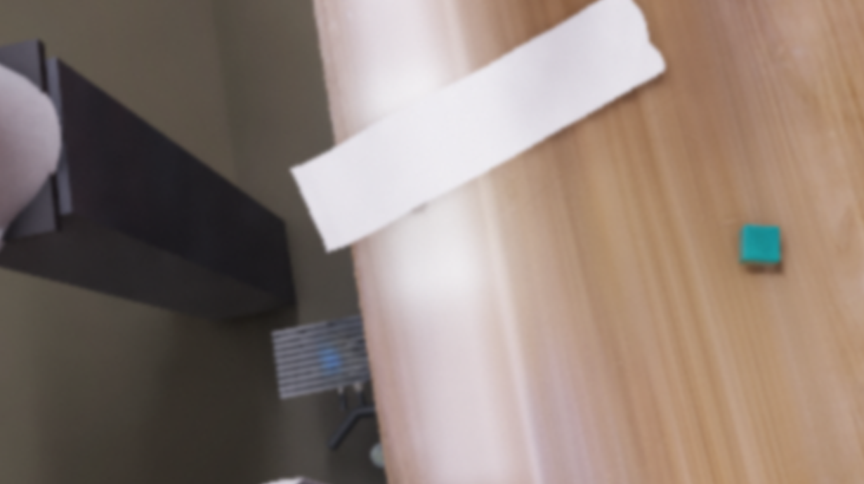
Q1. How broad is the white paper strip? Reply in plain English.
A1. The white paper strip: about 7.6 cm.

